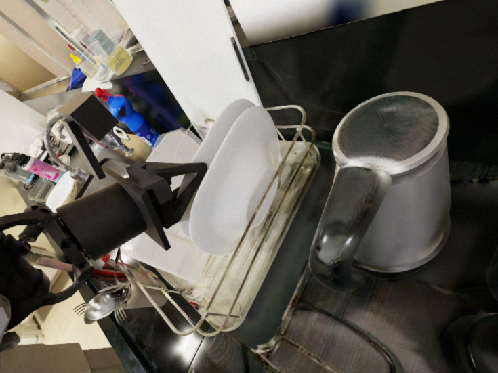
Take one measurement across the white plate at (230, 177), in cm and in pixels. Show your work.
Actual span ~ 21.9 cm
Opposite edges: (200, 249), (270, 116)
Apparent span = sqrt((270 - 200)**2 + (249 - 116)**2) = 150 px
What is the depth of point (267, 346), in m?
0.380
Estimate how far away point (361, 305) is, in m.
0.336
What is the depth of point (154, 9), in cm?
36.3
